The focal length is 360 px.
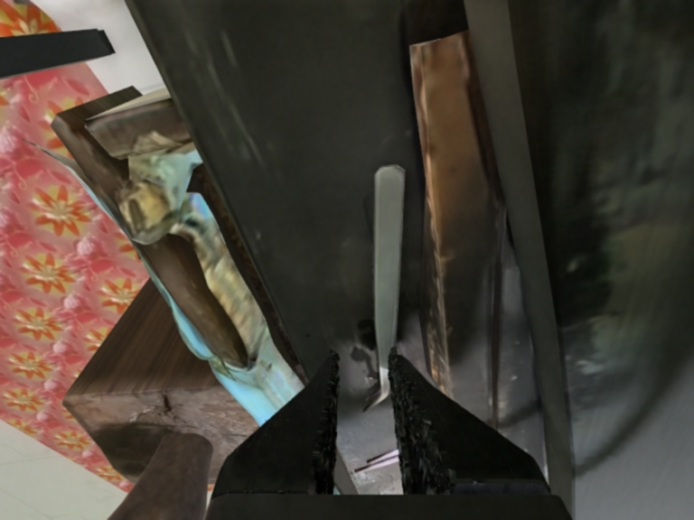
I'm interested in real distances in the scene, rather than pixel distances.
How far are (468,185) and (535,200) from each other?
2.7cm

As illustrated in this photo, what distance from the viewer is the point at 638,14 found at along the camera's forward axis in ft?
0.178

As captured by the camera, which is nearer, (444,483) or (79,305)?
(444,483)

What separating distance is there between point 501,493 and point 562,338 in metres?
0.041

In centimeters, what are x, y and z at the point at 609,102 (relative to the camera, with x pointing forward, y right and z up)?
(6.1, 4.4, 2.6)

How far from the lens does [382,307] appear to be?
0.472ft

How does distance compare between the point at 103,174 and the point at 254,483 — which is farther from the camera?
the point at 103,174

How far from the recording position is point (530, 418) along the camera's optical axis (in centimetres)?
16.0

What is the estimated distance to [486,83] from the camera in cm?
7.8

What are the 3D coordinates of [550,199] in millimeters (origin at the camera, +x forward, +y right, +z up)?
(71, 40, 12)

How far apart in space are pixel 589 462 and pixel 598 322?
0.073 meters

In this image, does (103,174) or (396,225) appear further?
(103,174)

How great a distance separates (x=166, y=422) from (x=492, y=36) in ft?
1.109

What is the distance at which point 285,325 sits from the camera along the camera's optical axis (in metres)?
0.155

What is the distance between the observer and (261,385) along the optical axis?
221 millimetres

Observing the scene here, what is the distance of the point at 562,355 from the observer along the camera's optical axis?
98 millimetres

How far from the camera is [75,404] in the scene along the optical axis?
0.937ft
